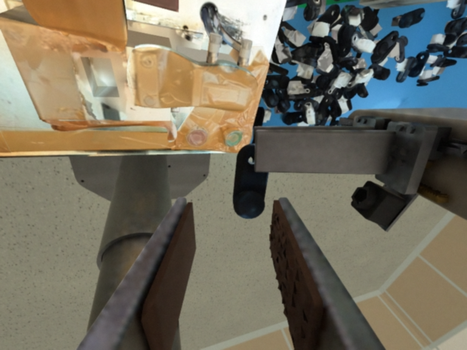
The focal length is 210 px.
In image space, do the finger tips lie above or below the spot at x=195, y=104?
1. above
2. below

2

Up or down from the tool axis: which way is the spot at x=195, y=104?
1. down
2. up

2

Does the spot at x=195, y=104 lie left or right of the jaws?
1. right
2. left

2

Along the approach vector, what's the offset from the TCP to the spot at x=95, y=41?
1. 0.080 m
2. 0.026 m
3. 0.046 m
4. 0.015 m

1

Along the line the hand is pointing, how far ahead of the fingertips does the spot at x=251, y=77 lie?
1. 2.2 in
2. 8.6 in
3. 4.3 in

3

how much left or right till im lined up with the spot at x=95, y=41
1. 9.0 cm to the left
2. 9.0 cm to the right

1

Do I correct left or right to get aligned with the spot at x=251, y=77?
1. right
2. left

1

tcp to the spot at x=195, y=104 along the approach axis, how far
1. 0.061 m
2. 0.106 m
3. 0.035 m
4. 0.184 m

2

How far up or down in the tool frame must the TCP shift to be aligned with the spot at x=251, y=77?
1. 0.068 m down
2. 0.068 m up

2

